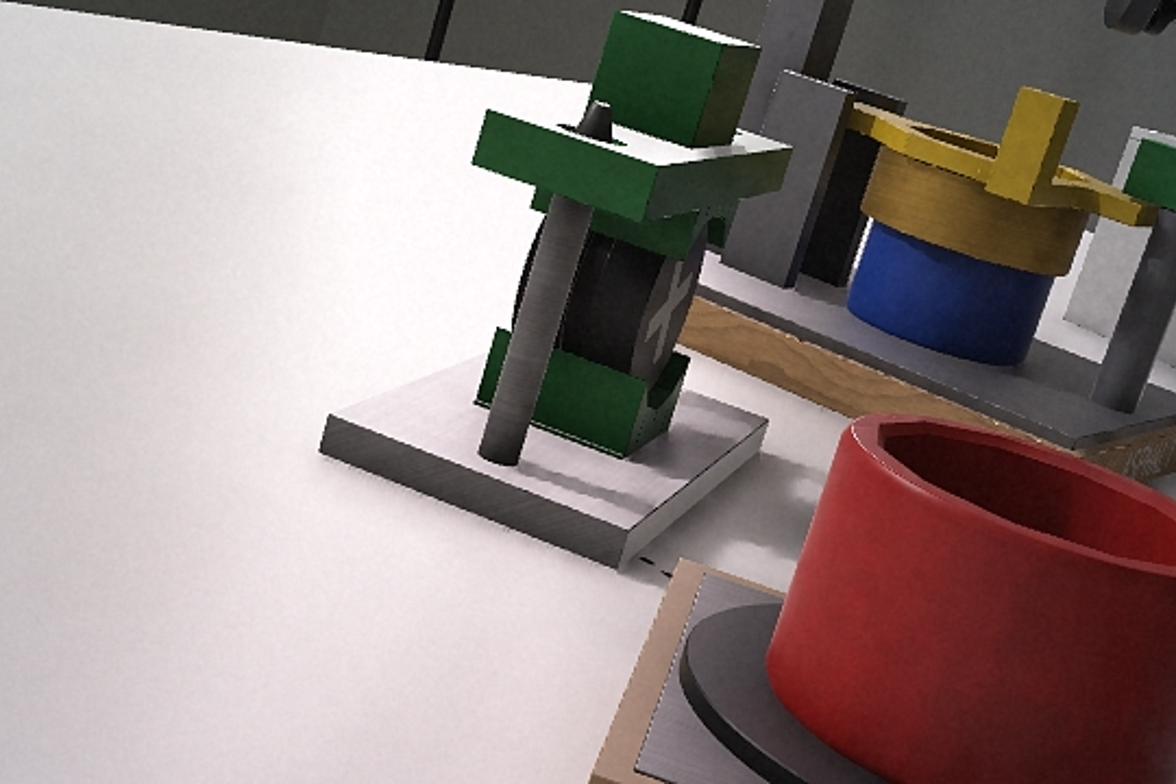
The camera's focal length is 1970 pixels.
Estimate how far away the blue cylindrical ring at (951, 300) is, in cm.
63.6
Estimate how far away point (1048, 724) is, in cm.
26.2
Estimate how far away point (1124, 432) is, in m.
0.602
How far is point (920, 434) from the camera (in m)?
0.304
